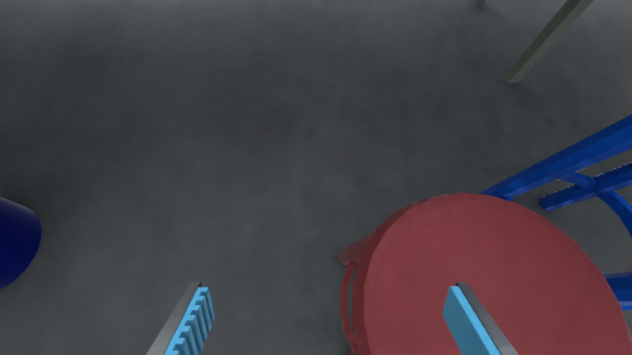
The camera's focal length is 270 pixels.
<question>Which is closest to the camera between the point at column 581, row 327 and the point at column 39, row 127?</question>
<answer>the point at column 581, row 327</answer>
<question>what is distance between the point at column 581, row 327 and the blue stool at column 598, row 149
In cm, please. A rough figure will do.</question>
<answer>about 28cm</answer>
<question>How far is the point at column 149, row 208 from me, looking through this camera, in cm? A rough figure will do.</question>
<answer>about 81cm</answer>
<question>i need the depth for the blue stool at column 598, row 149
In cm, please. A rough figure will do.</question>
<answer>about 41cm</answer>
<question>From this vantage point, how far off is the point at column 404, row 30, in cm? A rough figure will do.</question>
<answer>about 107cm</answer>
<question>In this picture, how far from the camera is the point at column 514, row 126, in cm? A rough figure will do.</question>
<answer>about 89cm</answer>
